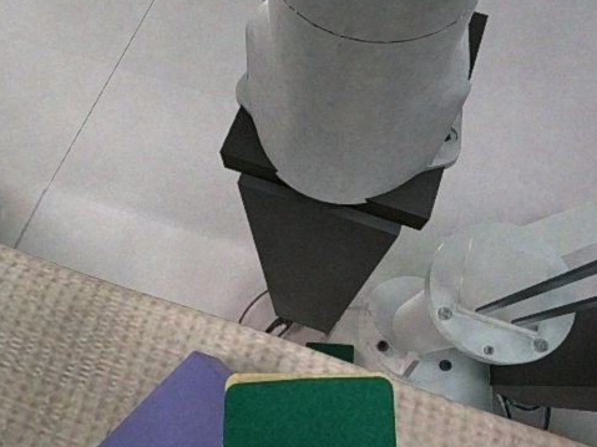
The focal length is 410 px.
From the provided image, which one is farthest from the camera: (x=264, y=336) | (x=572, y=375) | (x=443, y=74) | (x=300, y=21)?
(x=572, y=375)

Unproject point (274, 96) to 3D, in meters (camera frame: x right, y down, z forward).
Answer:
(-0.016, -0.080, 0.278)

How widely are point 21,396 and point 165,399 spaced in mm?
148

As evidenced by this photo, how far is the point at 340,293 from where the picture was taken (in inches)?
22.46

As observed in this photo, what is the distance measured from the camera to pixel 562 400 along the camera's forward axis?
0.73m

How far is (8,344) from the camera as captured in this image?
295 mm

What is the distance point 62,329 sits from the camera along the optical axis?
0.30 metres

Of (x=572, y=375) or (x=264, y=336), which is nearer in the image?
(x=264, y=336)

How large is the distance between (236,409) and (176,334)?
158 millimetres

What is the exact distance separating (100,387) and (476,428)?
27.1 centimetres

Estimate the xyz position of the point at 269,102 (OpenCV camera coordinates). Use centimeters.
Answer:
(-2.0, -8.0, 29.0)

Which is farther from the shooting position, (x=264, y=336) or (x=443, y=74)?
(x=264, y=336)

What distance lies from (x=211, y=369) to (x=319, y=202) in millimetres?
171

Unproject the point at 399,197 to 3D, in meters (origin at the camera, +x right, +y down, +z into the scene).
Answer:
(0.076, -0.018, 0.318)

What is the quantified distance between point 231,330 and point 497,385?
749mm

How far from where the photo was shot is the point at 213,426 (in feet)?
0.68

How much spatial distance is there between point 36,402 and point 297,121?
26.8 cm

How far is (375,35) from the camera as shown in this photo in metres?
0.20

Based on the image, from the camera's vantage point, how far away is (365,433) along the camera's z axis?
0.15m

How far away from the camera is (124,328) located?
0.30m

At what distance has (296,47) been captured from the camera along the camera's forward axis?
0.733 ft

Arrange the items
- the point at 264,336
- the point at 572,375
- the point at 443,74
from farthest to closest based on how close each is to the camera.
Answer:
1. the point at 572,375
2. the point at 264,336
3. the point at 443,74
